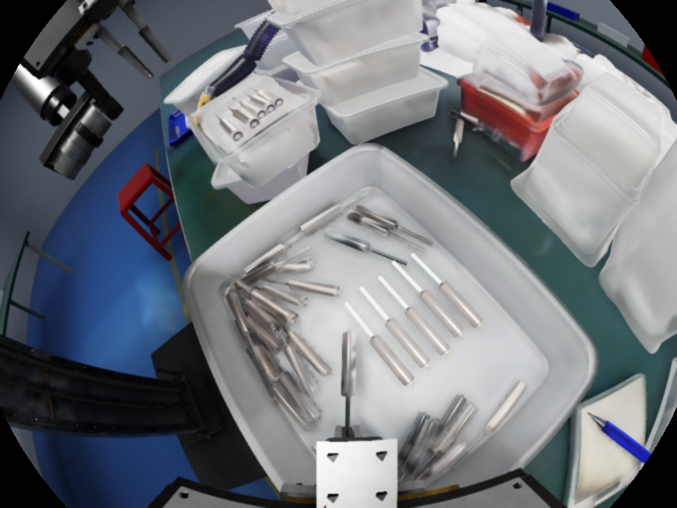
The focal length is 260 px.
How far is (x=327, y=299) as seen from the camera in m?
0.234

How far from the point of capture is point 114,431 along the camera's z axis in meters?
0.251

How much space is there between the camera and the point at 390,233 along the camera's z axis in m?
0.243

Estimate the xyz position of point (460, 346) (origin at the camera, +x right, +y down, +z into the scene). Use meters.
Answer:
(0.102, 0.077, 0.188)

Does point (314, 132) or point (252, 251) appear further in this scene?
point (252, 251)

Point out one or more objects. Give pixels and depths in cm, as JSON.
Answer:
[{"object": "metallic cylinder", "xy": [348, 353], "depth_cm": 17.4}, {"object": "dark blue ribbed hose", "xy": [249, 55], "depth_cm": 25.4}]

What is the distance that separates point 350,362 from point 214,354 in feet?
0.372

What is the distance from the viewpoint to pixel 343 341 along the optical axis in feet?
0.589

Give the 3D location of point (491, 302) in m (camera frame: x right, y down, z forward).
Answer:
(0.136, 0.043, 0.197)

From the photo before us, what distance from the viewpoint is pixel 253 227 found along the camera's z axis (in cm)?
24.3

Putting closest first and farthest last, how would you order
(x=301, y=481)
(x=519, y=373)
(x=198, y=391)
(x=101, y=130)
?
(x=301, y=481) → (x=519, y=373) → (x=101, y=130) → (x=198, y=391)

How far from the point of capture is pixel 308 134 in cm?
22.5

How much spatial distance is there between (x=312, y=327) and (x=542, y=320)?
200 mm

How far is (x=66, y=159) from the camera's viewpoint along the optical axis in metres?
0.190

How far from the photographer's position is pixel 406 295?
219 millimetres

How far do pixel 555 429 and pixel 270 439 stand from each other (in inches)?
8.31

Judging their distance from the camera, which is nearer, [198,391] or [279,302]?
[279,302]

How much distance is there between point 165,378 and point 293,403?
0.724m
